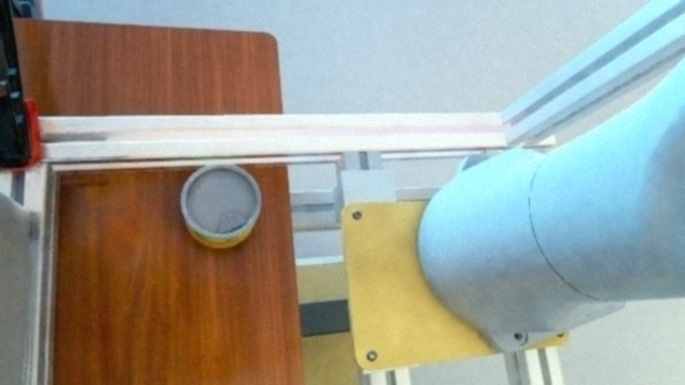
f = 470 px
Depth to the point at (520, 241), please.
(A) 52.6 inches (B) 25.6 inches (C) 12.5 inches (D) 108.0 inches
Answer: C
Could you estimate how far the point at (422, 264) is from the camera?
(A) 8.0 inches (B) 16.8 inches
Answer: B
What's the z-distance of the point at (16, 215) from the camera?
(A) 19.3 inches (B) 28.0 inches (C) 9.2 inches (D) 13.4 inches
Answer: D
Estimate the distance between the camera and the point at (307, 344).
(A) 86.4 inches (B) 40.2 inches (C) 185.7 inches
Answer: B
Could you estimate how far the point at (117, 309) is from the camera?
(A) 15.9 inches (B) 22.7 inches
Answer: A
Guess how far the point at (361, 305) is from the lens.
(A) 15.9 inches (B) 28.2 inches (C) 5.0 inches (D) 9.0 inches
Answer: A
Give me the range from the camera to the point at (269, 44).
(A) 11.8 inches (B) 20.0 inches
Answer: B
